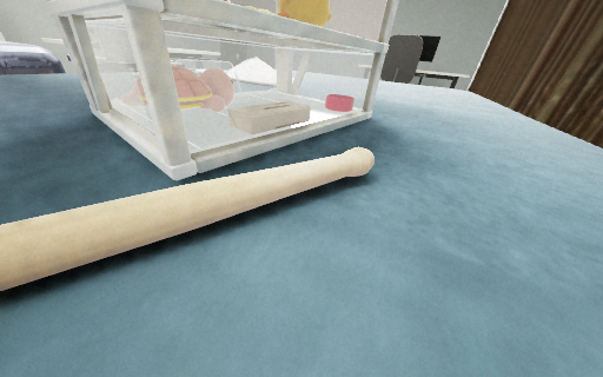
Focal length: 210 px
Query: Along the viewing direction, how far away is the wooden drumstick seen at (63, 242)? Reply in plain English.
Result: The range from the camera to the wooden drumstick seen at (63, 242) is 5.0 centimeters.
Query: Which has the lower depth value, the spot at pixel (594, 245) or the spot at pixel (542, 77)? Reply in plain English.
Result: Of the spot at pixel (594, 245) and the spot at pixel (542, 77), the camera is closer to the spot at pixel (594, 245).
Query: what is the distance from camera to the spot at pixel (451, 176) minus the distance to the spot at pixel (269, 309)
Reply in plain English.
Result: From the camera, the spot at pixel (451, 176) is more distant than the spot at pixel (269, 309) by 7.4 centimeters.
Query: For the spot at pixel (477, 138) and the spot at pixel (307, 352), how much farther from the camera is the first? Reply in plain English.
Result: Subtracting the depth of the spot at pixel (307, 352) from that of the spot at pixel (477, 138) gives 15.8 centimeters.
